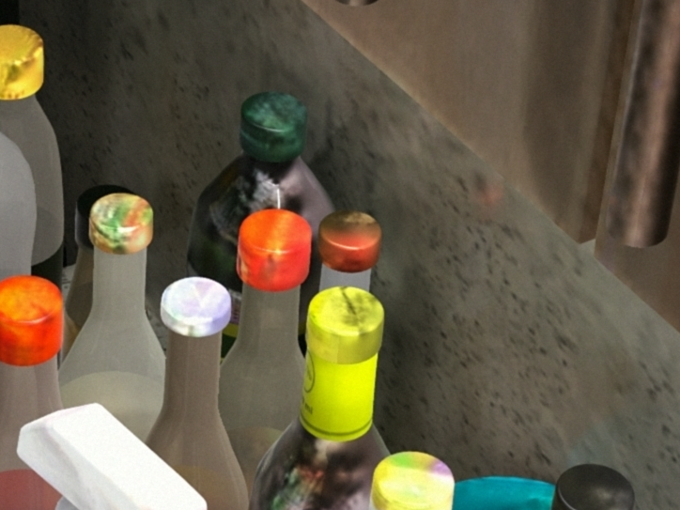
Q1. Compute the depth of the spot at pixel <511, 334> in camera coordinates.
A1. Roughly 1.20 meters.

Q2. Compute the depth of the spot at pixel <571, 78> in camera coordinates.
A2. Roughly 0.59 meters.

Q3. Compute the depth of the spot at pixel <237, 88> in camera coordinates.
A3. Roughly 1.34 meters.

Q4. Compute the depth of the spot at pixel <94, 23> in camera coordinates.
A4. Roughly 1.44 meters.

Q5. Compute the depth of the spot at pixel <208, 8> in camera coordinates.
A5. Roughly 1.34 meters.

Q6. Compute the depth of the spot at pixel <183, 192> in camera coordinates.
A6. Roughly 1.42 meters.

